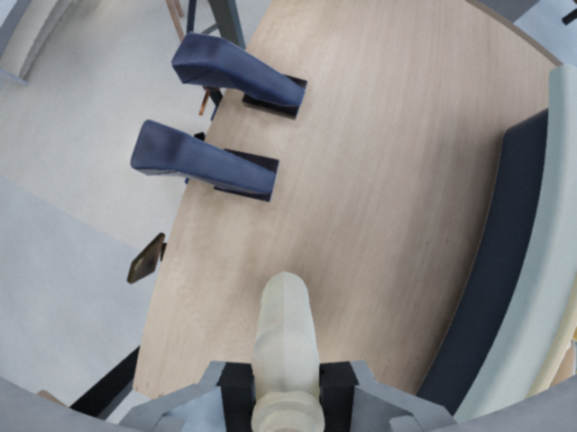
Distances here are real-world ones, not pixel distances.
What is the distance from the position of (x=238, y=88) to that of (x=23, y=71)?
146.7 cm

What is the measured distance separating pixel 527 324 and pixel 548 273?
0.074 feet

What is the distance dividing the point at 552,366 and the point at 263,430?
12.4 cm

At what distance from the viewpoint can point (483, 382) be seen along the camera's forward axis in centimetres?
8.9

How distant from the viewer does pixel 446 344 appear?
6.10 inches

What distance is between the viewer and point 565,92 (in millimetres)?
85

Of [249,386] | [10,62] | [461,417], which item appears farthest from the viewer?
[10,62]

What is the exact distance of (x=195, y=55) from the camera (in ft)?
0.403

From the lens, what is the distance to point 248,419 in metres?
0.065

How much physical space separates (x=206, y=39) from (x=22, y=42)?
5.047ft

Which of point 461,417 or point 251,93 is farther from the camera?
point 251,93

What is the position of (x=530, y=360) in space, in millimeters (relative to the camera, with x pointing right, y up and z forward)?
(104, -62, 83)

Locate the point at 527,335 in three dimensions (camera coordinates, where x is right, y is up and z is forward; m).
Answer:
(0.097, -0.049, 0.083)

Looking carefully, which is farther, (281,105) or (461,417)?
(281,105)

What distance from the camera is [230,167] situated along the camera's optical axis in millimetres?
135

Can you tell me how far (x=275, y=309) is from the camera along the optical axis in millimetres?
100

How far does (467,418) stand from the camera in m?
0.086
